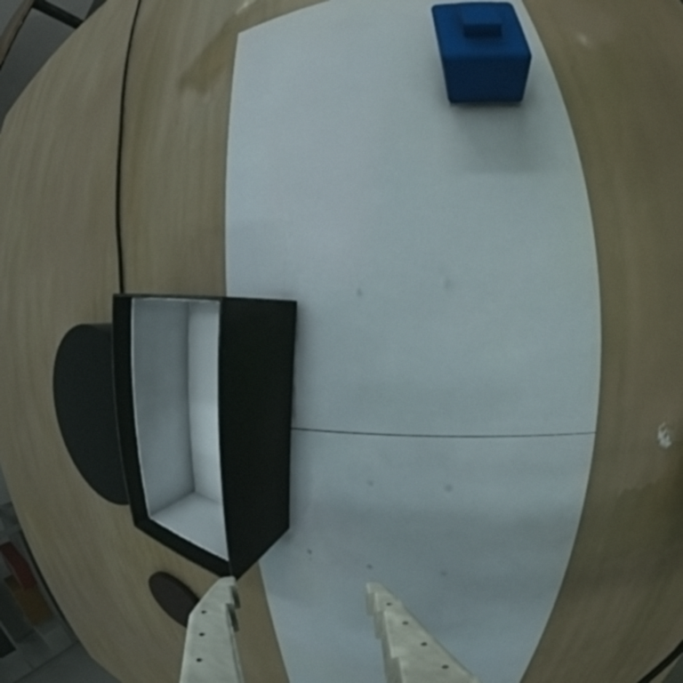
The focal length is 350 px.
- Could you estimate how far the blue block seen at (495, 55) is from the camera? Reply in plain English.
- The distance from the camera to the blue block seen at (495, 55) is 0.106 m.
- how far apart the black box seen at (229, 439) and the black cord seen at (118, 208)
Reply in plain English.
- A string stretched from the black box seen at (229, 439) to the black cord seen at (118, 208) would measure 0.233 m.
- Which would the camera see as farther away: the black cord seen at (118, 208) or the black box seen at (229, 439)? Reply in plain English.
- Between the black cord seen at (118, 208) and the black box seen at (229, 439), the more distant from the lens is the black cord.
